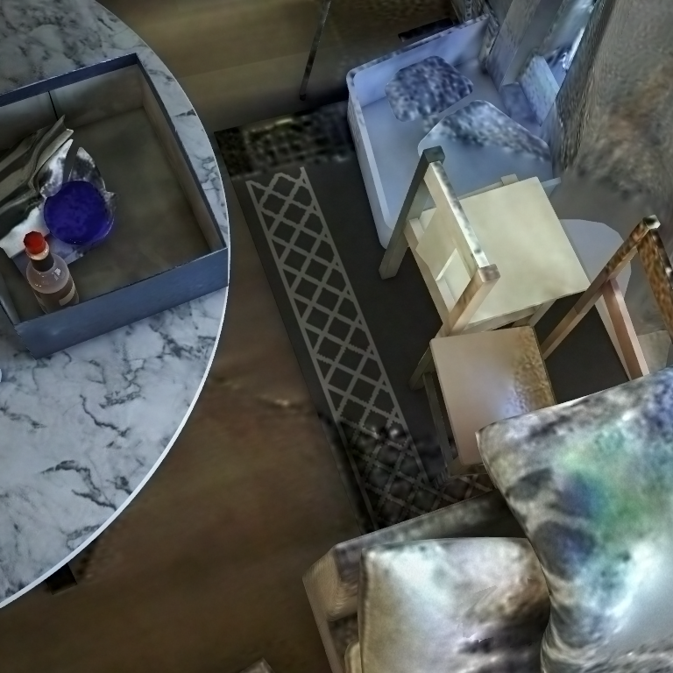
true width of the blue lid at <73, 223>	7.7 cm
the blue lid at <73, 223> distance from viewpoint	114.8 cm
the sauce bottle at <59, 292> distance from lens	109.1 cm
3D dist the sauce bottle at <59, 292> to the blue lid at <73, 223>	10.7 cm
